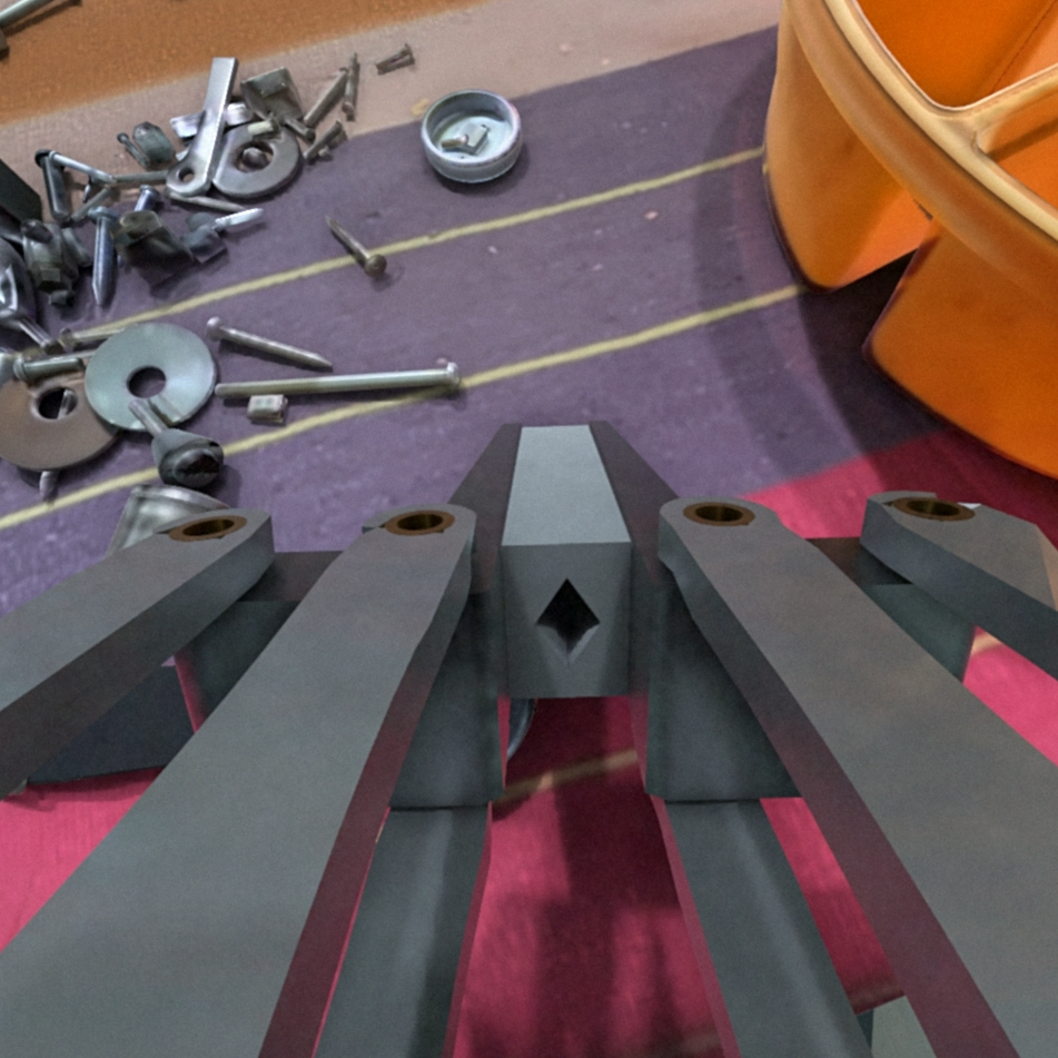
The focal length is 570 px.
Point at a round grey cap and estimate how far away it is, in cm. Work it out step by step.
Location: (491, 145)
Endpoints: (420, 135), (521, 135)
Span in pixels = 521 - 420 = 101 px
Real span ≈ 2.7 cm
Depth = focal length · real span / span in pixels = 570 · 2.7 / 101 = 15.2 cm
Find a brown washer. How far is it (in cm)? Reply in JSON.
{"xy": [17, 445], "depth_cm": 12.8}
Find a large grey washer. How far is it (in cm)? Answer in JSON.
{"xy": [128, 347], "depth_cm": 13.6}
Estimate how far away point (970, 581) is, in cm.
3.9
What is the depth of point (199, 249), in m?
0.145
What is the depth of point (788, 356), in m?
0.135
